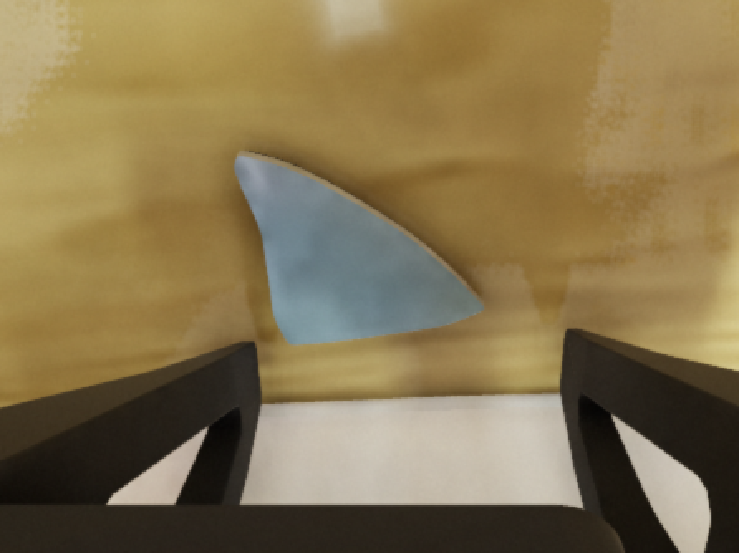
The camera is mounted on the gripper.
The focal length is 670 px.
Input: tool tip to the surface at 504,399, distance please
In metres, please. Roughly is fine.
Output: 0.03 metres in a straight line.
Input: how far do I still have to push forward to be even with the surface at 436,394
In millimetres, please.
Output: 11 millimetres more.
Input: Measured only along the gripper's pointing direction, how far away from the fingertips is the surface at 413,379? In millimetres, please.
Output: Something like 10 millimetres.
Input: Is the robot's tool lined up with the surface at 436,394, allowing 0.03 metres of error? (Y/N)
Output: Y.
